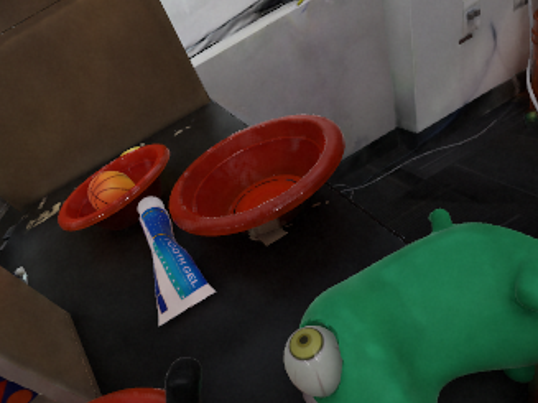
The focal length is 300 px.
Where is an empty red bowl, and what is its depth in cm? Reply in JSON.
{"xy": [260, 145], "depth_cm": 34.3}
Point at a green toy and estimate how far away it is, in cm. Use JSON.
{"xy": [366, 341], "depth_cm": 11.4}
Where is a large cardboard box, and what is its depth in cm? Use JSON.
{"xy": [94, 78], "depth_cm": 59.2}
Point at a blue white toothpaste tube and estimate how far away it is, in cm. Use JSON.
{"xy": [180, 285], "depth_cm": 25.7}
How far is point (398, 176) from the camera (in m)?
1.347
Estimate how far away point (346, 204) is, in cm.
26.4
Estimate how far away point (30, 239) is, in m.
0.529
